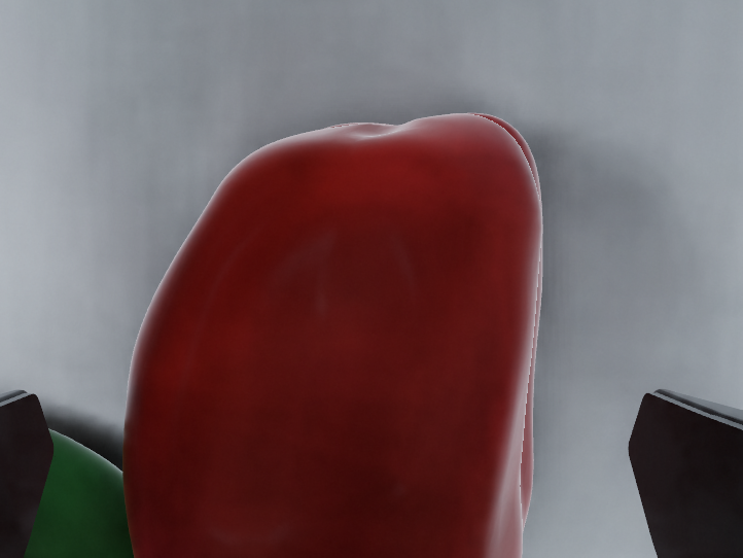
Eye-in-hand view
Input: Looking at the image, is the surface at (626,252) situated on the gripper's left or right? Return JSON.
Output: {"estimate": "right"}
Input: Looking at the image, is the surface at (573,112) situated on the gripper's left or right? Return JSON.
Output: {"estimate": "right"}
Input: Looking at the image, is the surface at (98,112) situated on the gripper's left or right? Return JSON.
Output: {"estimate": "left"}
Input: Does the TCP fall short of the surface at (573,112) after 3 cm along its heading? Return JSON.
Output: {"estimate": true}
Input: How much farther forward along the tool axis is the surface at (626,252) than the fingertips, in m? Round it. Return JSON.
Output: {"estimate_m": 0.05}
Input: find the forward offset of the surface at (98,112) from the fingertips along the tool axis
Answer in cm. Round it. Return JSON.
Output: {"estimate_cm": 6}
